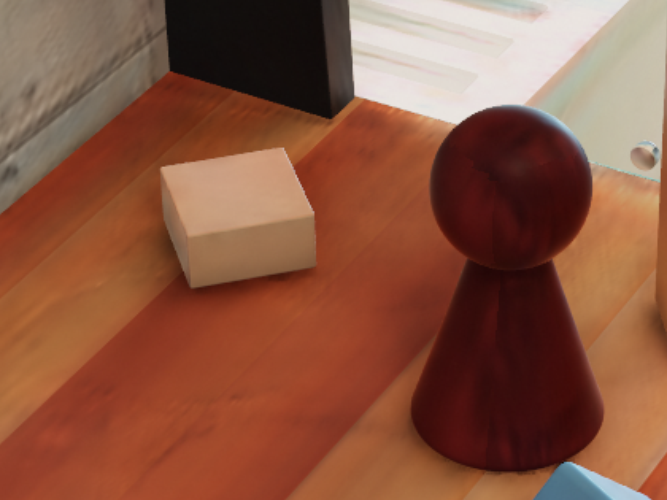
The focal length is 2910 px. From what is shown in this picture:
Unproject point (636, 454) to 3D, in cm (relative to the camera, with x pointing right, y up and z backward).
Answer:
(6.0, -4.1, -58.0)

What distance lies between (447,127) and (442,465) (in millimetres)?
125

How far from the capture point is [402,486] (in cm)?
57.3

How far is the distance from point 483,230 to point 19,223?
0.474ft

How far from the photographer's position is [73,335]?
61.8 cm

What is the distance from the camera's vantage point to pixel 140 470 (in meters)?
0.580

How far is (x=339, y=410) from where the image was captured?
59.4cm

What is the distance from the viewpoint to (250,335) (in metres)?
0.616

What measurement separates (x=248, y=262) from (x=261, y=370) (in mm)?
33

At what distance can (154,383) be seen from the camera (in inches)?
23.75

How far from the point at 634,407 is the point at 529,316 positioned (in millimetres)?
41

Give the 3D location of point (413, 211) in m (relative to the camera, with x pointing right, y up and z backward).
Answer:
(0.018, 0.009, -0.653)

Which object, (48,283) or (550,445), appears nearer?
(550,445)

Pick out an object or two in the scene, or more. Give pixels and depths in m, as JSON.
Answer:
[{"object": "small wood block", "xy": [218, 208], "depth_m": 0.629}]

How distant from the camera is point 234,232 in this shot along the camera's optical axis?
624mm

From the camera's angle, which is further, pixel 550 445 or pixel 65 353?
pixel 65 353

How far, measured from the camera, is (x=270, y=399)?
598mm
